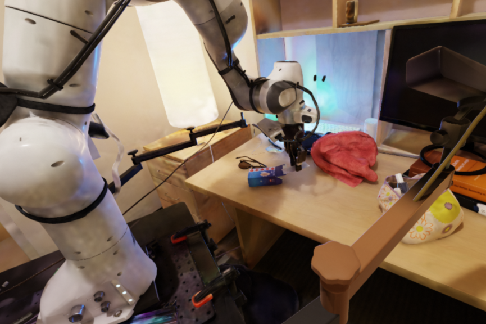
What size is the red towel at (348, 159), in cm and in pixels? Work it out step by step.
Physical span ≈ 23.1 cm
Endpoints: (312, 159), (375, 159)
Span in the image = 375 - 312 = 63 px
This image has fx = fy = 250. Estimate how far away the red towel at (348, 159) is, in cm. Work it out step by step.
Depth = focal length * physical span / span in the image = 250 * 23.1 / 63 = 91.7 cm
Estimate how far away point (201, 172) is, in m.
1.09
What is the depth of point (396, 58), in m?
0.88
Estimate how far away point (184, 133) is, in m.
1.66
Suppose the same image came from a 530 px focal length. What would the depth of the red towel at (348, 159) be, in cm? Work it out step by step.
Depth = focal length * physical span / span in the image = 530 * 23.1 / 63 = 194.3 cm
